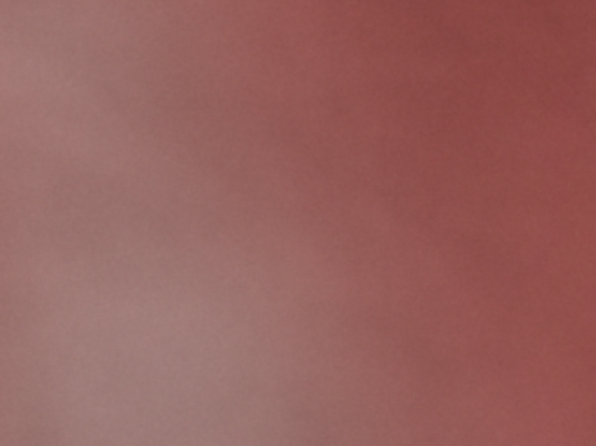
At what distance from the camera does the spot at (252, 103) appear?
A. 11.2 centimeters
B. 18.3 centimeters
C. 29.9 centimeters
A. 11.2 centimeters
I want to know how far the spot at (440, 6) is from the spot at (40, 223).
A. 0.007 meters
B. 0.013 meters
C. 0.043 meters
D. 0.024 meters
C. 0.043 meters
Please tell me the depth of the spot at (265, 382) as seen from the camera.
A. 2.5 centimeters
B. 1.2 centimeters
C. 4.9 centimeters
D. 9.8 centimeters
D. 9.8 centimeters
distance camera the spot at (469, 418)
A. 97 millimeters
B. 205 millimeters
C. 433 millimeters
A. 97 millimeters
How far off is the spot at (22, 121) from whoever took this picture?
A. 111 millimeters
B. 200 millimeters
A. 111 millimeters
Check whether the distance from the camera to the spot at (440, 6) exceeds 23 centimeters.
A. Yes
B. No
B. No
